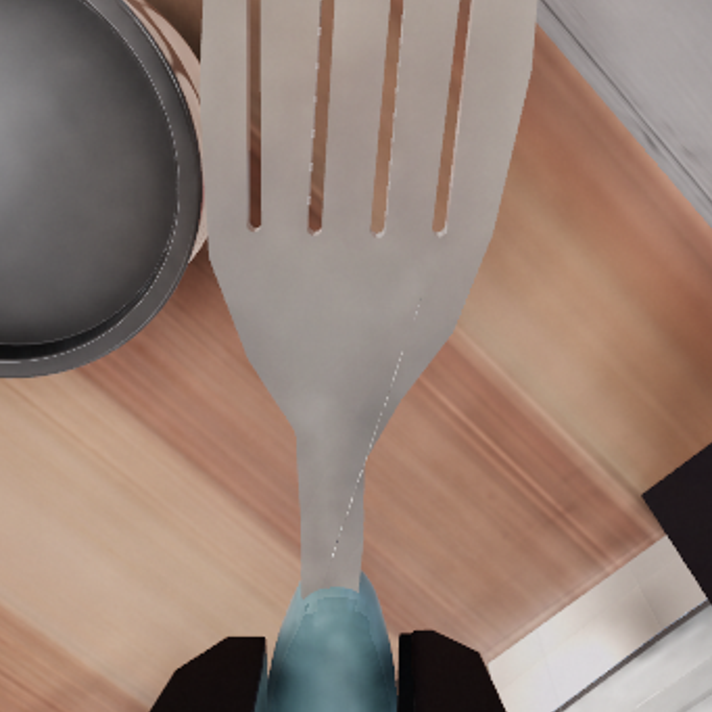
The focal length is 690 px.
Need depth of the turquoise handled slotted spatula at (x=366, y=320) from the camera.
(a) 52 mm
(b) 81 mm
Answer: b
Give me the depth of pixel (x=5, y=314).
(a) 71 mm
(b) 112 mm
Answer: b
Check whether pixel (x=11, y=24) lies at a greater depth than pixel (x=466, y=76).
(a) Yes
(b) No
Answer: a
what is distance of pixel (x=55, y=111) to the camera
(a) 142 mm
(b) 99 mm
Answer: b
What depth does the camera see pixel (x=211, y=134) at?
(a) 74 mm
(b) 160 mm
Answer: a
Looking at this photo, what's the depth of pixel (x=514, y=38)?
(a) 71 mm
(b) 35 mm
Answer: a
